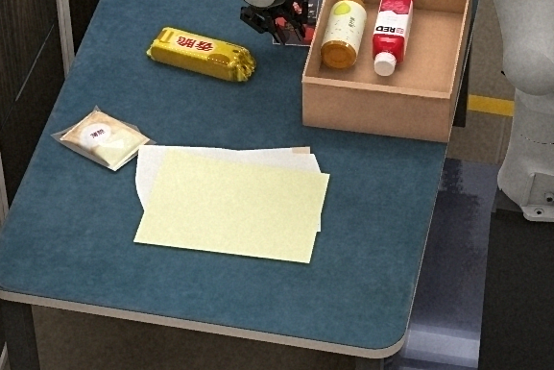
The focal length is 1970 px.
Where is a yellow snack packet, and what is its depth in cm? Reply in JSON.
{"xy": [177, 43], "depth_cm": 359.3}
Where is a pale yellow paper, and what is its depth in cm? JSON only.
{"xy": [206, 209], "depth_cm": 332.7}
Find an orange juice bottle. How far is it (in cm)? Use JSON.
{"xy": [351, 17], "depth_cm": 359.1}
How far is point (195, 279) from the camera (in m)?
3.216
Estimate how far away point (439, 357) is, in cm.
368.7
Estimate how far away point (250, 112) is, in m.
3.511
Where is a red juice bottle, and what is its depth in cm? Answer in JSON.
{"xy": [401, 13], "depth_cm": 360.3}
